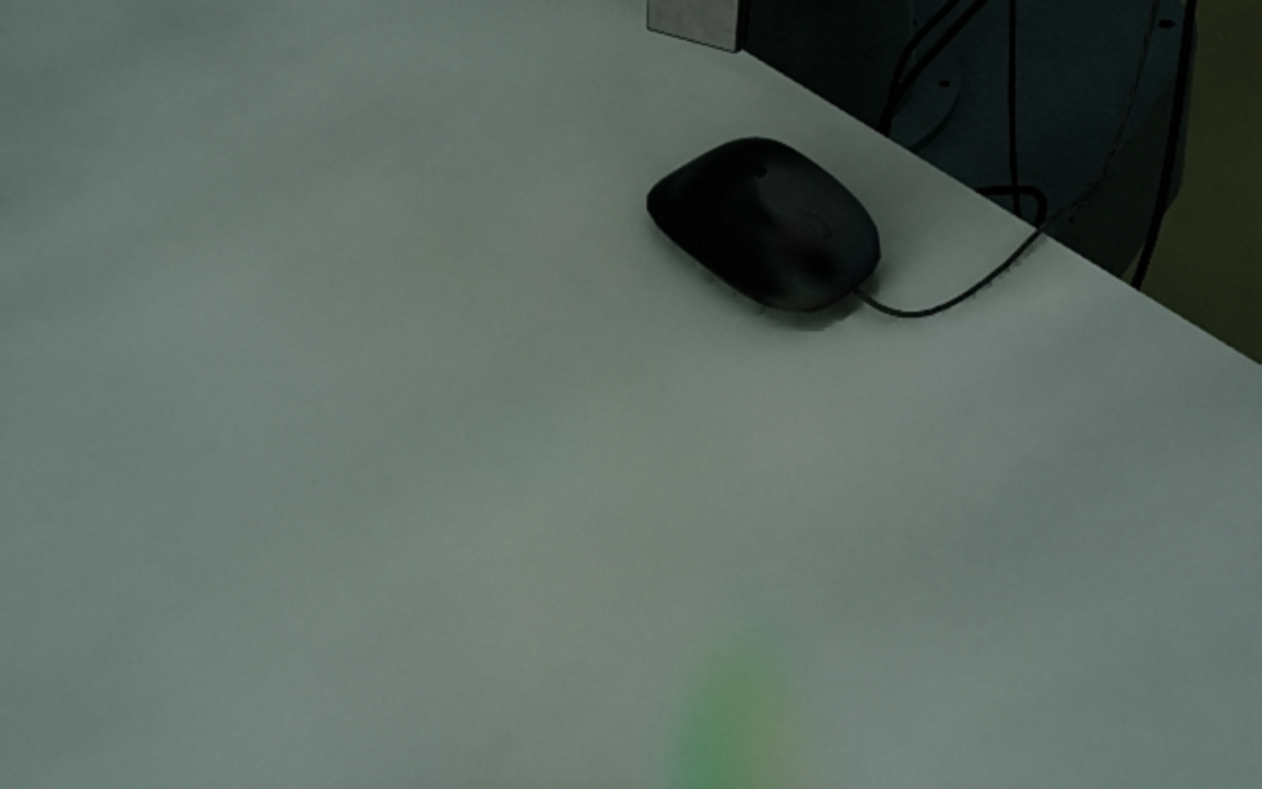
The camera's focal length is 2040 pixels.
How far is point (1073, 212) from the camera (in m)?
1.439
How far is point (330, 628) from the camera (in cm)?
73.3
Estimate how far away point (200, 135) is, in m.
0.964
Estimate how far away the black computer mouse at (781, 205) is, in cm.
85.1
